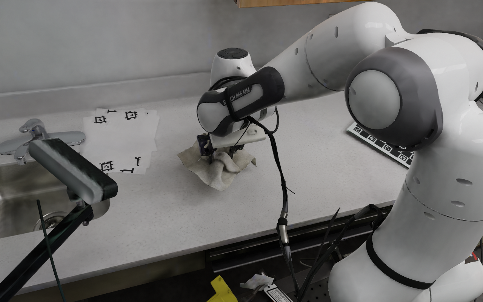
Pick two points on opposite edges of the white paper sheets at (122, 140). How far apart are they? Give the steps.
Actual size ≈ 22.4 cm
Endpoints: (85, 139), (154, 141)
Size in the image = √((154 − 85)² + (141 − 139)²) = 69 px
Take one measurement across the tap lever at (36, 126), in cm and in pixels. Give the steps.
Actual size ≈ 6.8 cm
Endpoints: (23, 124), (45, 128)
Size in the image = √((45 − 23)² + (128 − 124)²) = 22 px
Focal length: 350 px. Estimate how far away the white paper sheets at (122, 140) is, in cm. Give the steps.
Distance = focal length × actual size ÷ size in the image = 350 × 22.4 ÷ 69 = 113.6 cm
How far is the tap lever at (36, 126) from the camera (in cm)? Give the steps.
Distance = focal length × actual size ÷ size in the image = 350 × 6.8 ÷ 22 = 108.2 cm
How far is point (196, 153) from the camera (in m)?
1.040
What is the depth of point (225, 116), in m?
0.672
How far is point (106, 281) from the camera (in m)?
0.948
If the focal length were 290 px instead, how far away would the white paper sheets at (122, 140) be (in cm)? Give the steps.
Distance = focal length × actual size ÷ size in the image = 290 × 22.4 ÷ 69 = 94.1 cm
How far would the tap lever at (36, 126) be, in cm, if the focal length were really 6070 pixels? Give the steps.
Distance = focal length × actual size ÷ size in the image = 6070 × 6.8 ÷ 22 = 1876.2 cm
